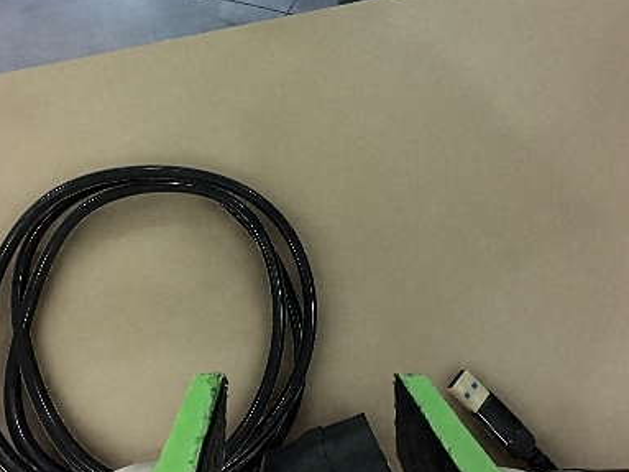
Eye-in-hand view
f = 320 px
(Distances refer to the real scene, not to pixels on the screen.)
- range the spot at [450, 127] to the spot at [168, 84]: 169 mm
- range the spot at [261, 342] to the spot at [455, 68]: 195 mm
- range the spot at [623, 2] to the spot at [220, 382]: 326 mm
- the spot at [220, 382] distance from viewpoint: 86 mm
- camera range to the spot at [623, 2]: 223 mm
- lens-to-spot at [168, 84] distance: 173 mm
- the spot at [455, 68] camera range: 199 mm
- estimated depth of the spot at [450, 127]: 192 mm
